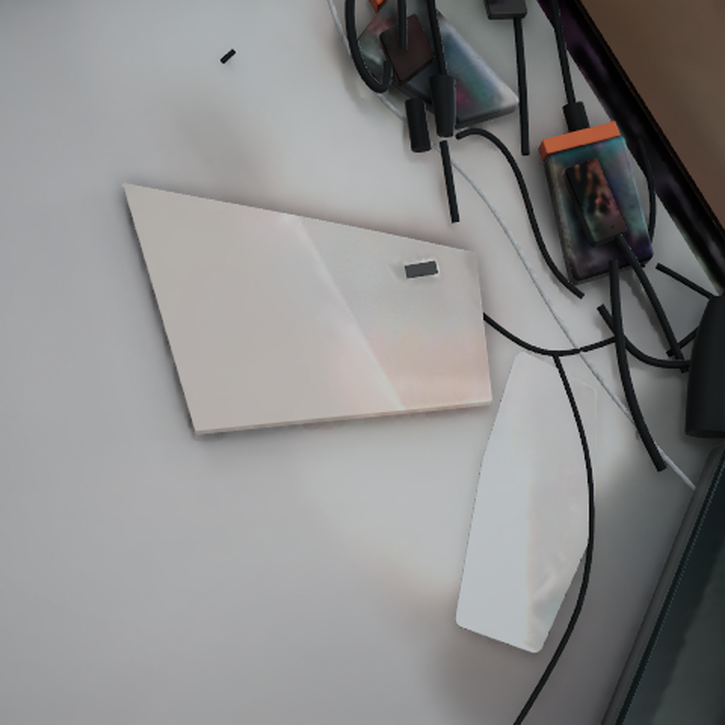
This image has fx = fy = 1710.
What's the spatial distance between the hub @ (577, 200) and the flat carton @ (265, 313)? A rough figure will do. It comes to 8 inches.
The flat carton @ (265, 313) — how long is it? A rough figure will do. It's about 7 inches long.
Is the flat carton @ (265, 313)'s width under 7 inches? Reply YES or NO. YES
